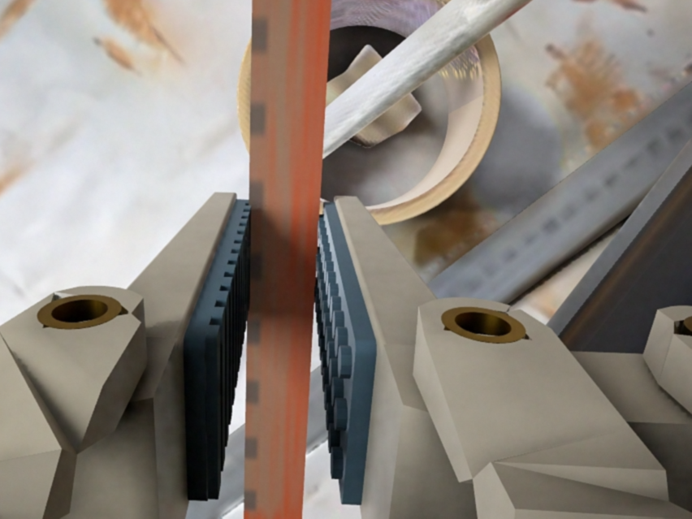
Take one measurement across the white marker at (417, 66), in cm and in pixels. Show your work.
Physical size ≈ 1.5 cm
Endpoints: (400, 43), (427, 79)
Size in the image = sqrt((427 - 400)^2 + (79 - 43)^2) = 45 px
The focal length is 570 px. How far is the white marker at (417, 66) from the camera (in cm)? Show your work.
Depth = focal length * physical size / size in the image = 570 * 1.5 / 45 = 19.0 cm
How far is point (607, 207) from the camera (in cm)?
22.9
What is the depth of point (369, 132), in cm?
23.5
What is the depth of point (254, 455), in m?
0.115
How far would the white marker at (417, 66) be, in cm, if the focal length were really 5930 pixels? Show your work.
Depth = focal length * physical size / size in the image = 5930 * 1.5 / 45 = 197.7 cm
